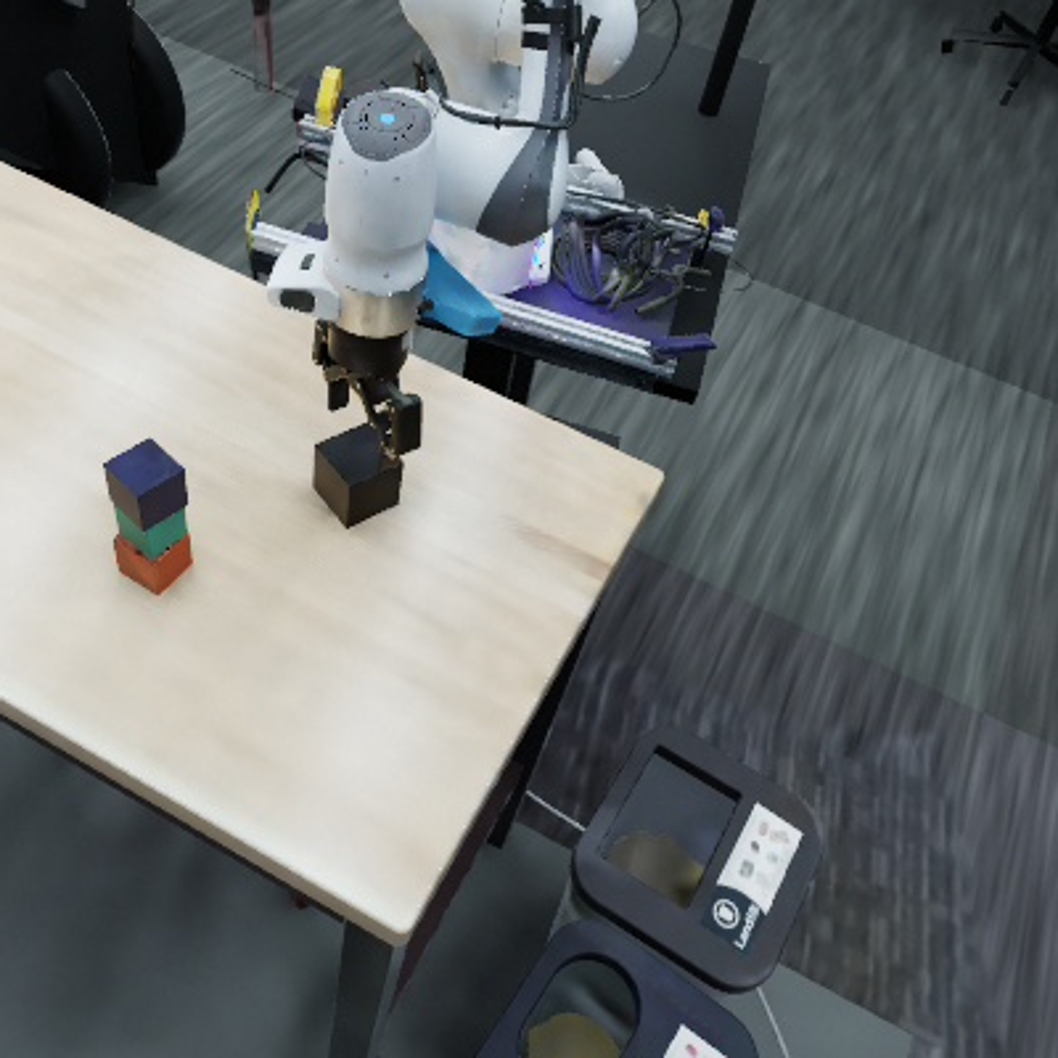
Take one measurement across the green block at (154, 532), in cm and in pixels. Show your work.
Actual size ≈ 6.0 cm
Edges: (119, 531), (187, 533)
Size in pixels = √((187 - 119)² + (533 - 531)²) = 68 px
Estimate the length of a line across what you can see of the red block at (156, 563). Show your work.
Actual size ≈ 7.0 cm
Edges: (116, 565), (192, 562)
Size in pixels = √((192 - 116)² + (565 - 562)²) = 76 px
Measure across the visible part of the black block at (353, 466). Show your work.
Actual size ≈ 9.2 cm
Edges: (338, 434), (377, 513)
Size in pixels = √((377 - 338)² + (513 - 434)²) = 88 px
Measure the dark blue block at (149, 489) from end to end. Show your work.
Actual size ≈ 6.9 cm
Edges: (126, 450), (167, 518)
Size in pixels = √((167 - 126)² + (518 - 450)²) = 79 px
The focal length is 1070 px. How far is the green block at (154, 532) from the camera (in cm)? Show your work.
Depth = focal length × actual size / size in pixels = 1070 × 6.0 / 68 = 94.4 cm
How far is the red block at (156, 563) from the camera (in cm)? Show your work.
Depth = focal length × actual size / size in pixels = 1070 × 7.0 / 76 = 98.6 cm
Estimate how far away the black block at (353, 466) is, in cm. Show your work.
Depth = focal length × actual size / size in pixels = 1070 × 9.2 / 88 = 111.9 cm
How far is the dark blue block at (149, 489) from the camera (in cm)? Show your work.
Depth = focal length × actual size / size in pixels = 1070 × 6.9 / 79 = 93.5 cm
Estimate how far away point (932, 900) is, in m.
2.003
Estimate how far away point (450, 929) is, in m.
1.857
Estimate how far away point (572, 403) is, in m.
2.703
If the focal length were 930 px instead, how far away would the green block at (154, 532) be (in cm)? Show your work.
Depth = focal length × actual size / size in pixels = 930 × 6.0 / 68 = 82.1 cm
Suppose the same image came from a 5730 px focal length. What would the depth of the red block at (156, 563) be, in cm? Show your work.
Depth = focal length × actual size / size in pixels = 5730 × 7.0 / 76 = 527.8 cm
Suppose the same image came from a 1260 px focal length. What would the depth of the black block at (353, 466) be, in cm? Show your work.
Depth = focal length × actual size / size in pixels = 1260 × 9.2 / 88 = 131.7 cm
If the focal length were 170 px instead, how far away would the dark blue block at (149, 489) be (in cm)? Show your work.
Depth = focal length × actual size / size in pixels = 170 × 6.9 / 79 = 14.8 cm
